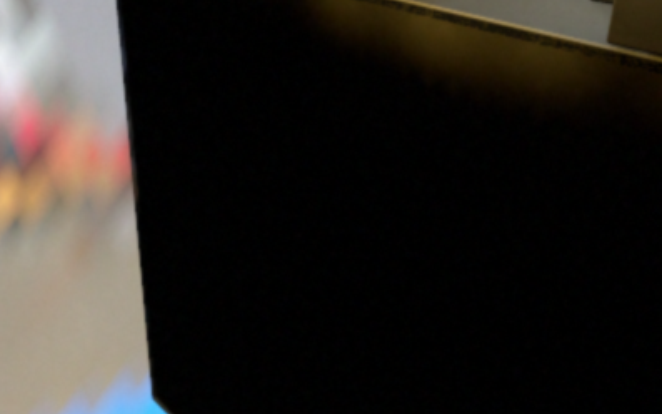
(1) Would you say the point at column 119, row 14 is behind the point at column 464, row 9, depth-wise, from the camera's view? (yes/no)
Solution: Yes.
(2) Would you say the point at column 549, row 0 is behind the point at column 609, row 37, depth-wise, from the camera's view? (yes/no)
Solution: Yes.
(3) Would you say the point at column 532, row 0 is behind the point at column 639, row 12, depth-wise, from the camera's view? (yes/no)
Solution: Yes.
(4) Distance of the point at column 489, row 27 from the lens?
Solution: 1.13 m.
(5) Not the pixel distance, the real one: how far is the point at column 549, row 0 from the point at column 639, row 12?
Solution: 0.33 m.
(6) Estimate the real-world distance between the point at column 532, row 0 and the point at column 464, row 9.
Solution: 0.16 m.
